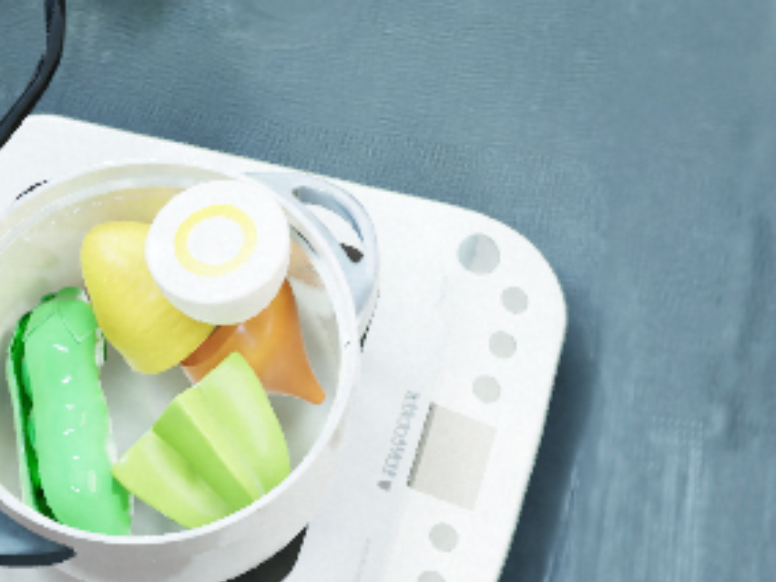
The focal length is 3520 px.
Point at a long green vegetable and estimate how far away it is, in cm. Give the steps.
Pixel: (75, 348)
Edge pixels: (35, 423), (108, 410)
Span in pixels = sqrt((108 - 35)^2 + (423 - 410)^2) = 74 px
Real span ≈ 2.1 cm
Depth = focal length * real span / span in pixels = 3520 * 2.1 / 74 = 99.9 cm
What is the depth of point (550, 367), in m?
1.018
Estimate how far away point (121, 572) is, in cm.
96.2
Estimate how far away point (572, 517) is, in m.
1.026
